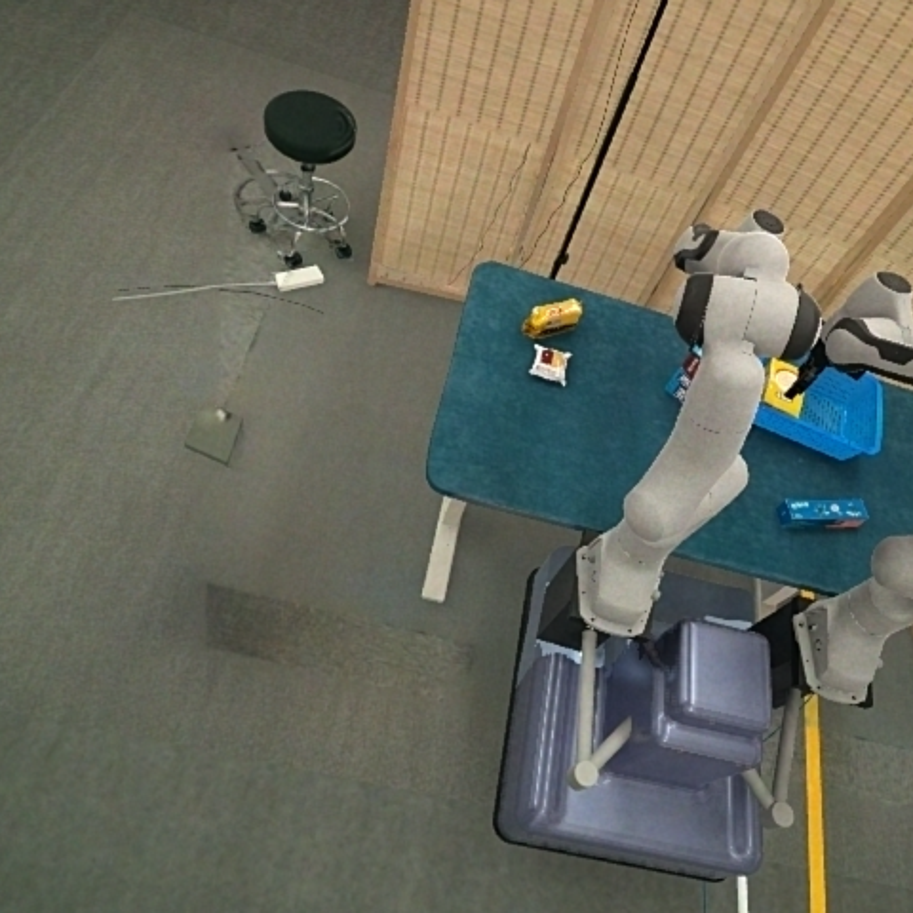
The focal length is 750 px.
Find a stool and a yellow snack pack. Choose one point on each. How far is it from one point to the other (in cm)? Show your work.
Stool: at (326, 128), depth ≈ 249.0 cm
Yellow snack pack: at (567, 320), depth ≈ 188.1 cm
Difference in the image plane ≈ 105.9 cm
Depth difference = 249.0 − 188.1 = 60.9 cm
Distance = √(difference in the image plane² + depth difference²) = √(105.9² + 60.9²) = 122.2 cm
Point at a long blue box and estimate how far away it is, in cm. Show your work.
Pixel: (837, 510)
Edge pixels: (776, 512), (867, 512)
Size in pixels = 867 − 776 = 91 px
True size ≈ 22.6 cm
Depth = focal length × true size / size in pixels = 750 × 22.6 / 91 = 186.3 cm
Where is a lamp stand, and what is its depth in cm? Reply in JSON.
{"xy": [617, 116], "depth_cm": 194.2}
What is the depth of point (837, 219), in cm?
232.3
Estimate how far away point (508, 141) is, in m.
2.336
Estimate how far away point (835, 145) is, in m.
2.150
